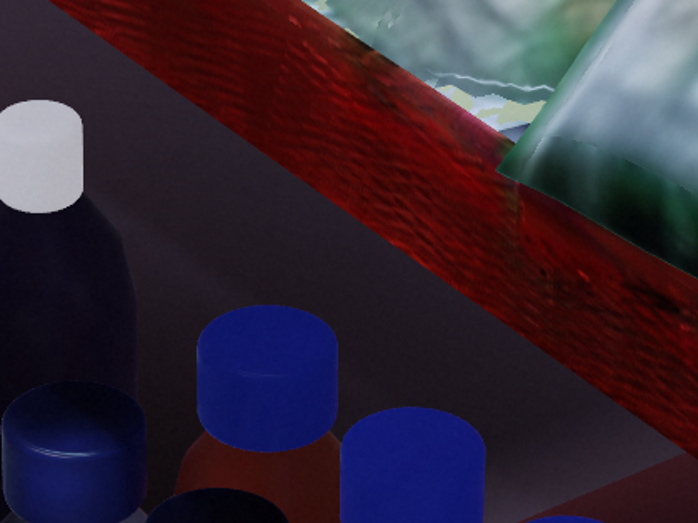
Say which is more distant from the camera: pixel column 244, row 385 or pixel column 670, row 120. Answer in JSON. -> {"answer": "pixel column 244, row 385"}
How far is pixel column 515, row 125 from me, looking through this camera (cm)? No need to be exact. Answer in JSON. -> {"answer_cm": 128}
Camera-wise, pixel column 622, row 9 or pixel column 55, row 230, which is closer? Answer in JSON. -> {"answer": "pixel column 622, row 9"}
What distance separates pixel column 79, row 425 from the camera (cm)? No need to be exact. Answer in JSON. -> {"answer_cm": 147}
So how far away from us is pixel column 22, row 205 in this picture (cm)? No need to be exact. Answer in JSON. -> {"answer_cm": 162}
